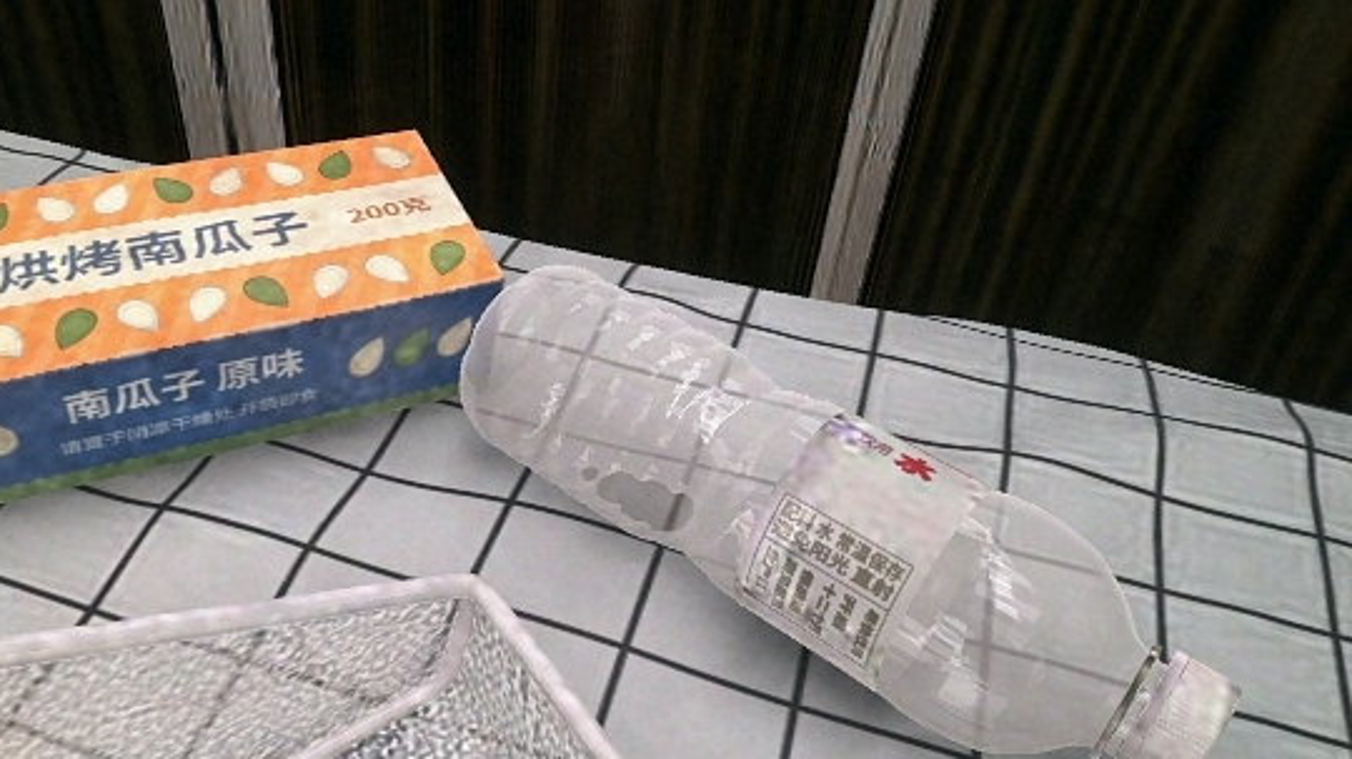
How wide must the gripper open to fit around the clear plastic bottle seen at 950,567? I need it in centimeters. Round it. Spell it out. Six centimetres
Find the distance between the clear plastic bottle seen at 950,567 and the camera. I need it in centimeters. Round it. Spell it out. Twenty-nine centimetres
I need the length of the clear plastic bottle seen at 950,567. I need it in centimeters. Round it. Spell it out. Nineteen centimetres
